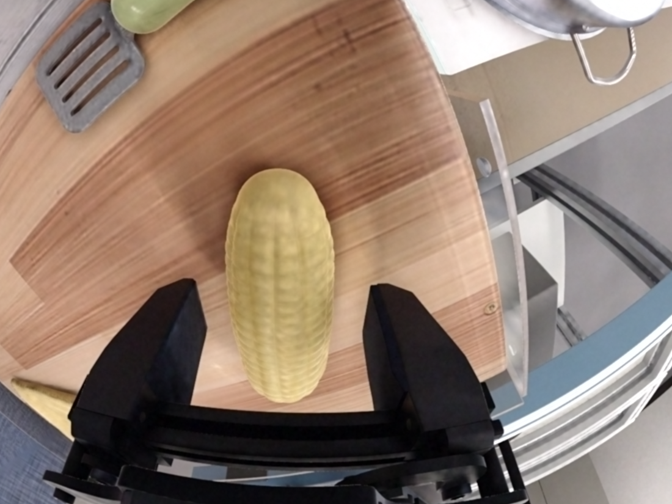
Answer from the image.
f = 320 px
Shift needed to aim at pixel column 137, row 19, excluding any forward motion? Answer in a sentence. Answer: The move is 3.5 cm left and 8.5 cm up.
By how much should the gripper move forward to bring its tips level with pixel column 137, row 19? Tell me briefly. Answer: Roughly 0.9 cm ahead of the tips.
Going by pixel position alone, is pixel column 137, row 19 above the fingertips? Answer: Yes.
